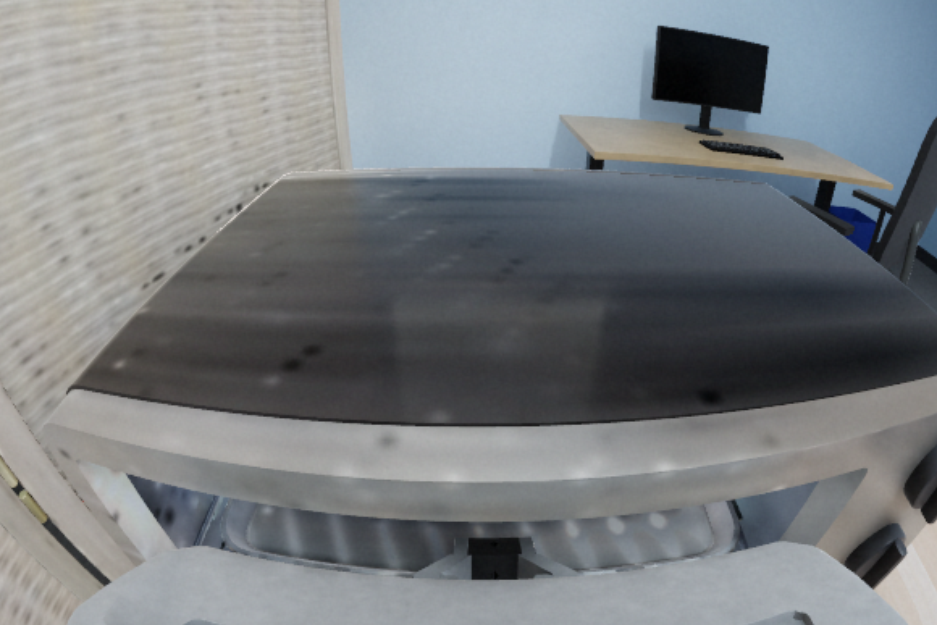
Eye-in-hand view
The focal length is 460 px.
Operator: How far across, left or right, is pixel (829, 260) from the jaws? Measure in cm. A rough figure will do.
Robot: Right: 19 cm
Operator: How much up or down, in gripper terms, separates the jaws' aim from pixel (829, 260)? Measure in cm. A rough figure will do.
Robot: Up: 12 cm
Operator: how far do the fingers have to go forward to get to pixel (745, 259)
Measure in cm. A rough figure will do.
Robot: 4 cm
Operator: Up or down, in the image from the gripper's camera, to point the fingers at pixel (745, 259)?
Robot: Up
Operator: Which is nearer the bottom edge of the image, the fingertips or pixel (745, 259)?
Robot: The fingertips
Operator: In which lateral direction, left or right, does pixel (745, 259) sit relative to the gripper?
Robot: Right
